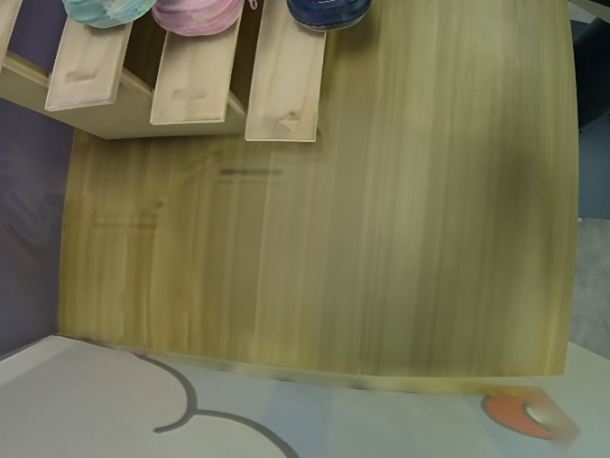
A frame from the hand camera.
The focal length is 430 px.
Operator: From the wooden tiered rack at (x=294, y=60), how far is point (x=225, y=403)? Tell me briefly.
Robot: Measured point to point, the wooden tiered rack at (x=294, y=60) and point (x=225, y=403) are 32.3 cm apart.
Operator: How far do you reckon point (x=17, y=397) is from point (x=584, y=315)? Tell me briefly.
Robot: The estimated distance from point (x=584, y=315) to point (x=17, y=397) is 131.4 cm.
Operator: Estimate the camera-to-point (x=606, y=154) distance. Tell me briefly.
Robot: Point (x=606, y=154) appears at a camera distance of 83.1 cm.
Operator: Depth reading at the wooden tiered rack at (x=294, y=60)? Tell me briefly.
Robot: The wooden tiered rack at (x=294, y=60) has a depth from the camera of 37.5 cm.
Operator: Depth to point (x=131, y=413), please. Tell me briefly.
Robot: The estimated depth of point (x=131, y=413) from the camera is 32.6 cm.
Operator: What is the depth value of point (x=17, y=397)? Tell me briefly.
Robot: Point (x=17, y=397) sits 30.2 cm from the camera.
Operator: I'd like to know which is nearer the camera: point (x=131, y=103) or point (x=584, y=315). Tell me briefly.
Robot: Of point (x=131, y=103) and point (x=584, y=315), the camera is closer to point (x=131, y=103).
